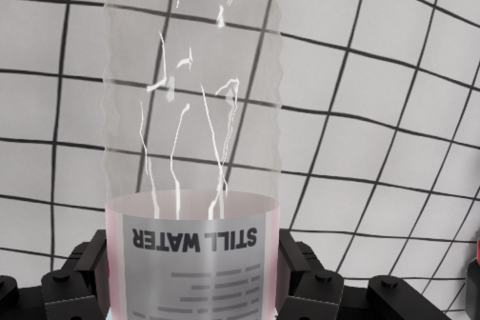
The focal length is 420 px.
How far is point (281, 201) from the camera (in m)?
0.244
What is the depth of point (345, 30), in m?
0.198
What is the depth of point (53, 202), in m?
0.232
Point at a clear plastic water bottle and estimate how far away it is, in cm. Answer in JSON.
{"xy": [178, 27], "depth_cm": 10.7}
